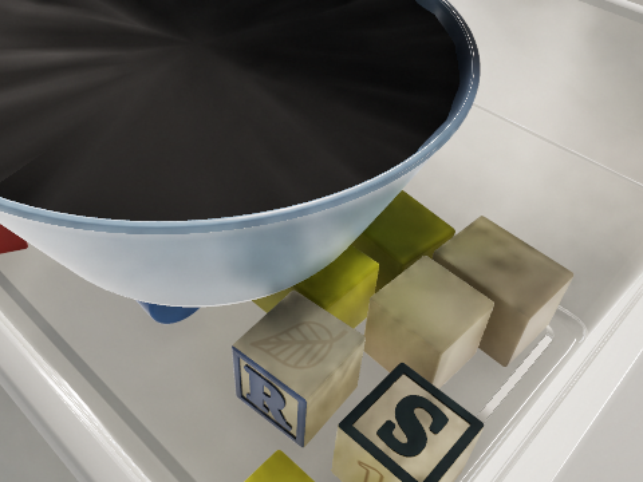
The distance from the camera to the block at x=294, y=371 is 186 millimeters.
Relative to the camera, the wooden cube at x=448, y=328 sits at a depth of 200 millimeters.
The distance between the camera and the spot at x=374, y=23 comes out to 214 millimeters.
